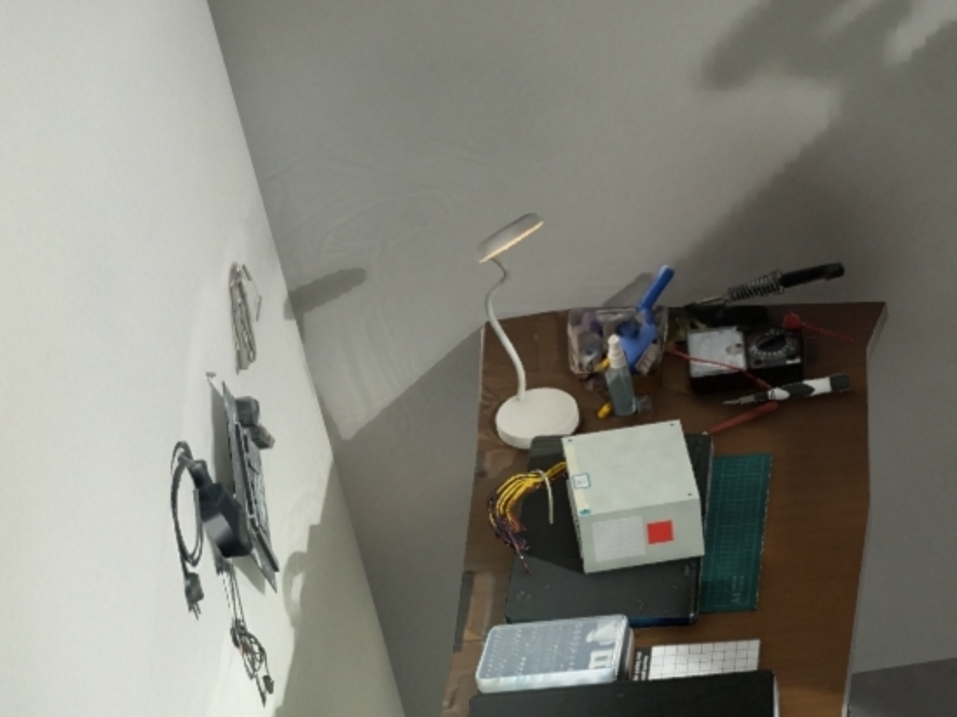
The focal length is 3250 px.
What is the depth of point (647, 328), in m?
4.263
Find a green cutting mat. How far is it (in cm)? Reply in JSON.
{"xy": [746, 494], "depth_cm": 403.7}
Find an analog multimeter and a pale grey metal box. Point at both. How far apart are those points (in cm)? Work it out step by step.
Analog multimeter: pixel (745, 351), depth ≈ 422.6 cm
Pale grey metal box: pixel (617, 506), depth ≈ 386.9 cm
Difference in the image plane ≈ 25.6 cm
Depth difference = 422.6 − 386.9 = 35.7 cm
Distance = √(difference in the image plane² + depth difference²) = √(25.6² + 35.7²) = 43.9 cm
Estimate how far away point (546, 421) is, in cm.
419.4
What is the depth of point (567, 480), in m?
4.011
